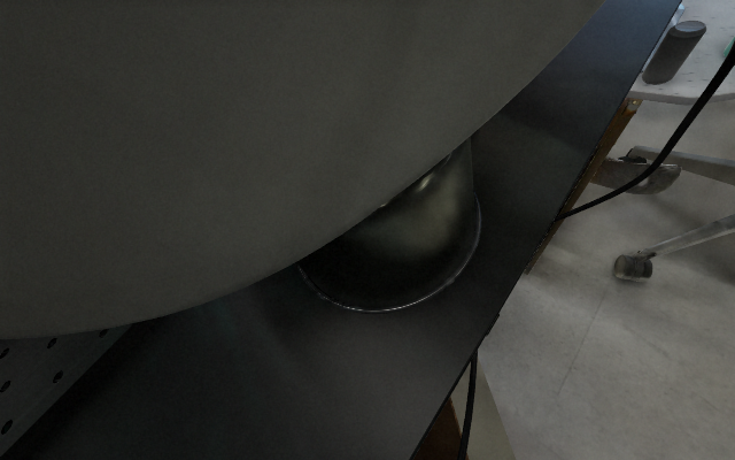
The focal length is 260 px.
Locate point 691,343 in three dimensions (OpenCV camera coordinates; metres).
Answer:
(0.740, 0.258, 0.585)

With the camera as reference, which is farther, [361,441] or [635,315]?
[635,315]

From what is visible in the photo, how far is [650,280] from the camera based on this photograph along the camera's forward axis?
2.190 feet

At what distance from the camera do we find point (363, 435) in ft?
0.29

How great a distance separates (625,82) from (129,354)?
0.974ft

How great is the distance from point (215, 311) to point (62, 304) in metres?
0.10

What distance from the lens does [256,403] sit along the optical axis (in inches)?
4.08

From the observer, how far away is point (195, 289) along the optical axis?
5.0 centimetres

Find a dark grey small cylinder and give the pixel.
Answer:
(657, 71)

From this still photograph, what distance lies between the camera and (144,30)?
2.3cm

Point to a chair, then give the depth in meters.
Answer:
[633, 265], 0.642 meters

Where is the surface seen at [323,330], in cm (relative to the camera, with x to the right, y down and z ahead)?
(-1.9, 4.4, 11.2)

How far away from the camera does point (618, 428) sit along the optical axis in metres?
0.55

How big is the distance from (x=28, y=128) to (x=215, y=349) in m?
0.12

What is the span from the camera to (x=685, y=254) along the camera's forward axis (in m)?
0.68

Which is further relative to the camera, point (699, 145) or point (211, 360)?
point (699, 145)

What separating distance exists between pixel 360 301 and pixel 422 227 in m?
0.05

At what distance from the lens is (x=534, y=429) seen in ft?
1.90

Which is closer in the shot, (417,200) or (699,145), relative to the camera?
(417,200)
